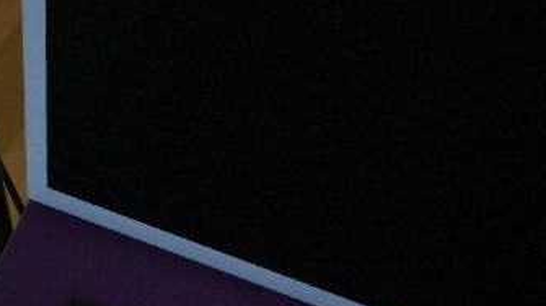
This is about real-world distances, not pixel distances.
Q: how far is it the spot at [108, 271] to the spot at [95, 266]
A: about 6 mm
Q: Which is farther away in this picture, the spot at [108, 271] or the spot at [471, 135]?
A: the spot at [108, 271]
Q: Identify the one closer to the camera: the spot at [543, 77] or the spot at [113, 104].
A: the spot at [543, 77]
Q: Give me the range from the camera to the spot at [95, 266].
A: about 602 mm
